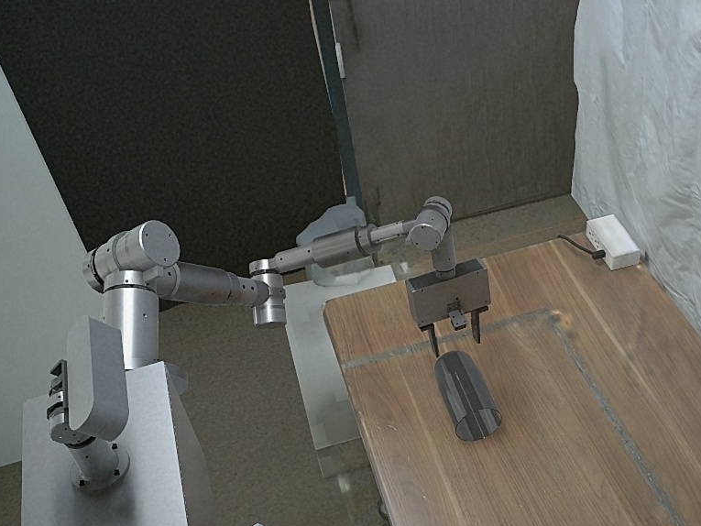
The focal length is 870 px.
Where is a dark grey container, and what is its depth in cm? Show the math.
Position in the image: (473, 419)
Endpoints: (448, 351), (484, 437)
Size in pixels = sqrt((484 - 448)^2 + (437 - 351)^2) = 93 px
True size ≈ 18.4 cm
Distance from the camera = focal length * true size / size in pixels = 870 * 18.4 / 93 = 172.1 cm
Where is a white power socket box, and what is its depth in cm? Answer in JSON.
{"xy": [613, 236], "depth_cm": 202.3}
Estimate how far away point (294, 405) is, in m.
2.914
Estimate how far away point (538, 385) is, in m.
1.783
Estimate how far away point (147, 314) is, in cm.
126.5
